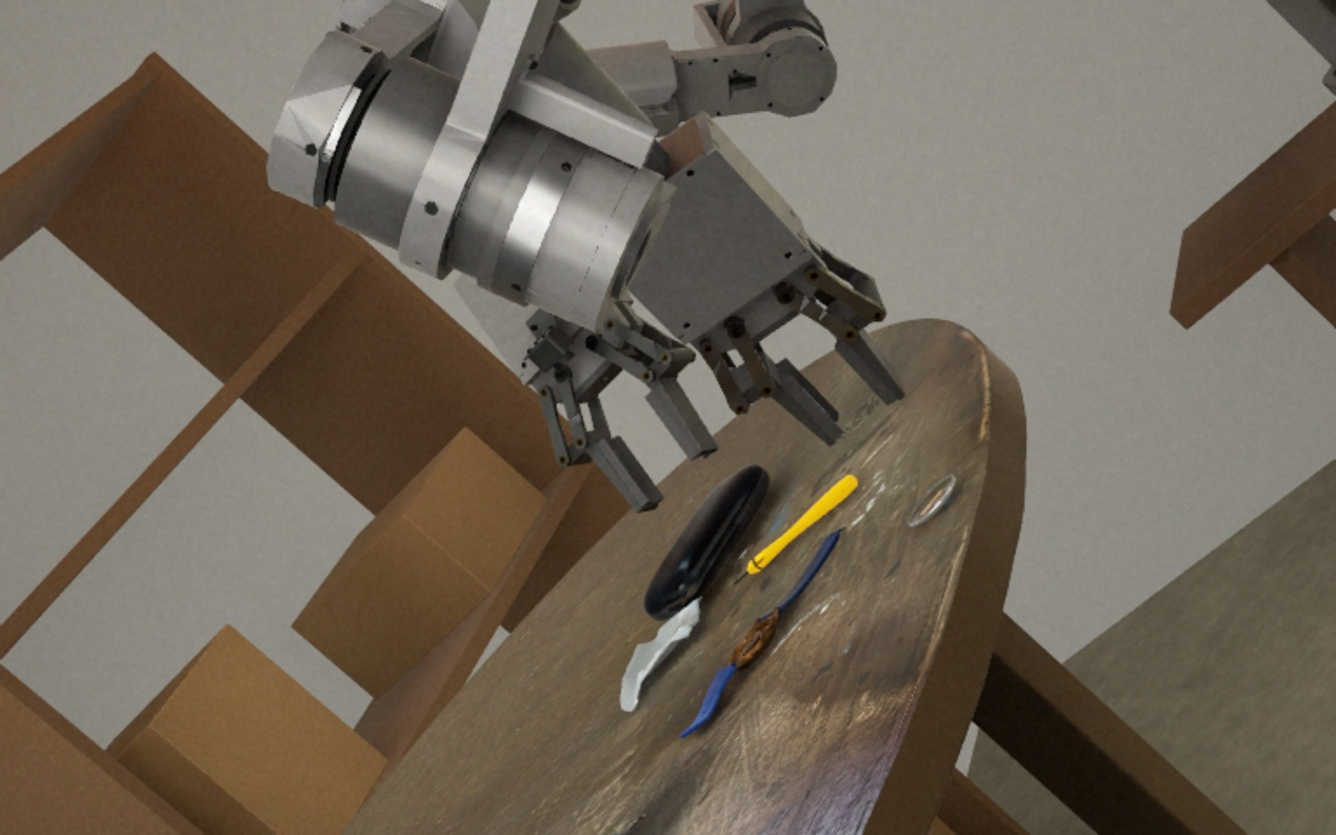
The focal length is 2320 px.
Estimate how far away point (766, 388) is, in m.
1.329
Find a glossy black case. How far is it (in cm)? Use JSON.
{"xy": [667, 592], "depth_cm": 153.9}
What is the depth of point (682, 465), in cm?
198.3
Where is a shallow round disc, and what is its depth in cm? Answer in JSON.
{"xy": [933, 503], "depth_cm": 124.1}
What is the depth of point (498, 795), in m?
1.612
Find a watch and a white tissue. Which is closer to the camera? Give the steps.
Watch: at (750, 653), depth ~ 131.0 cm
White tissue: at (653, 658), depth ~ 149.3 cm
Comparison: 131.0 < 149.3
Closer to the camera: watch
